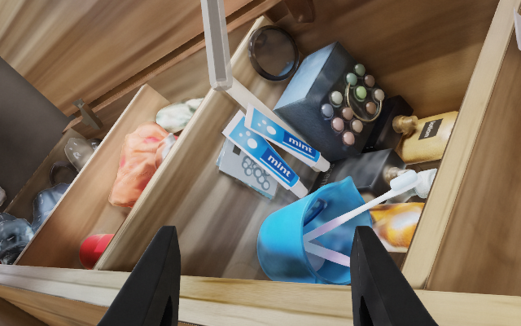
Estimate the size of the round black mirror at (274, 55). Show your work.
True size ≈ 7.0 cm
Edge pixels: (260, 27), (286, 79)
Size in pixels = √((286 - 260)² + (79 - 27)²) = 58 px
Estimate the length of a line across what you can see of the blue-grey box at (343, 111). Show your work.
True size ≈ 12.2 cm
Edge pixels: (297, 70), (369, 134)
Size in pixels = √((369 - 297)² + (134 - 70)²) = 96 px
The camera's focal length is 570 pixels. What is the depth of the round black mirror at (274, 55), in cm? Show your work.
Distance = focal length × true size / size in pixels = 570 × 7.0 / 58 = 68.8 cm
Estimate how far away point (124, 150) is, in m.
0.921
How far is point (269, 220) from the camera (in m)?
0.655
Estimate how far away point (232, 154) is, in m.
0.655
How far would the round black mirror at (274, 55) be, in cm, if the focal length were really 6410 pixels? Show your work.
Distance = focal length × true size / size in pixels = 6410 × 7.0 / 58 = 773.6 cm
